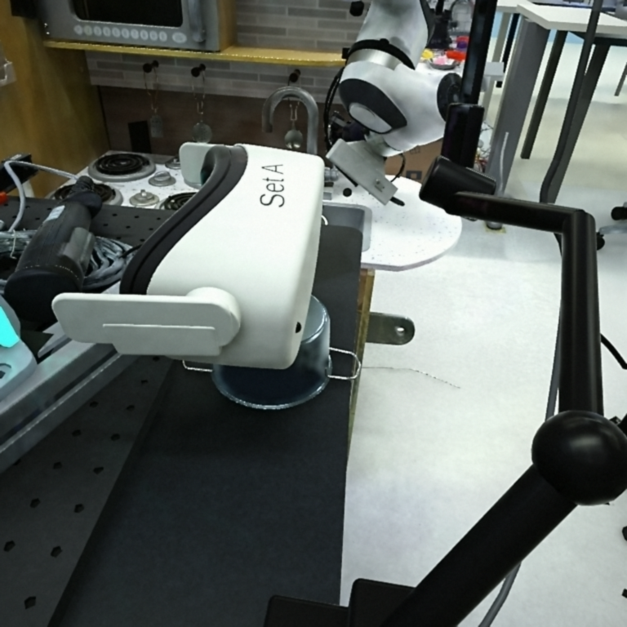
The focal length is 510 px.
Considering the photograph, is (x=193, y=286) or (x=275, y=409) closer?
(x=193, y=286)

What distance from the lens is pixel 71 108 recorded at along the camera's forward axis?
0.997 metres

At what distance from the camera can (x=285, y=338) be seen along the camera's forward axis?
265 millimetres

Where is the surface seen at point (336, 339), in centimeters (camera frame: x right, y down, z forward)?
(2.0, 2.2, 43.5)

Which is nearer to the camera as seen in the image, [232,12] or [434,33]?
[232,12]

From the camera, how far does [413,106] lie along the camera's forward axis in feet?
2.292

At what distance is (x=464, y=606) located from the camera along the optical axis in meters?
0.193

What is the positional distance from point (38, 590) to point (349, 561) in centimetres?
85.5

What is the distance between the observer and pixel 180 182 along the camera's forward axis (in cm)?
103.3

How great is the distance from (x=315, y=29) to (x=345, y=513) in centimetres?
96.3

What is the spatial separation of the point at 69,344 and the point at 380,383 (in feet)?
3.731

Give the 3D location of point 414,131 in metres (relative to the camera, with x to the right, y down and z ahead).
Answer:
(0.146, -0.264, 0.740)

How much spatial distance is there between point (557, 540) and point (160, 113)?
1.229 metres

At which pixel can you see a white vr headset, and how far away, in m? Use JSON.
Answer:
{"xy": [255, 276], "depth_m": 0.252}

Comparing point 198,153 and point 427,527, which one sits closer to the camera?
point 198,153

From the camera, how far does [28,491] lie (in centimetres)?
29.1

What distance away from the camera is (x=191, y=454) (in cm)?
33.2

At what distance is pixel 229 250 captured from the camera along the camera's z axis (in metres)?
0.255

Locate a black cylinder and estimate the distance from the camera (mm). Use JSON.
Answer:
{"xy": [65, 233], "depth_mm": 434}

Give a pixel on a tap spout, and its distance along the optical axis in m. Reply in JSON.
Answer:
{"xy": [311, 132], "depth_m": 0.944}
